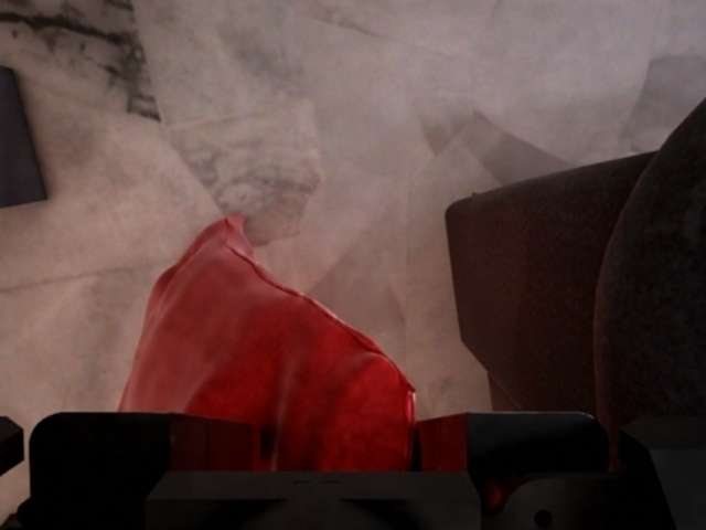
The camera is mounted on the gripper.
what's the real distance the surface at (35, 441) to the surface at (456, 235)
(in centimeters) 47.9 cm
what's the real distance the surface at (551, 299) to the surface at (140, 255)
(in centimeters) 48.6 cm
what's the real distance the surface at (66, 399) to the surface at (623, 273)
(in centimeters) 67.6 cm
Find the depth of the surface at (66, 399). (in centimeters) 69.5 cm
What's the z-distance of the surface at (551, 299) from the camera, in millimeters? 346 mm
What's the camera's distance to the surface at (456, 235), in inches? 22.2 in
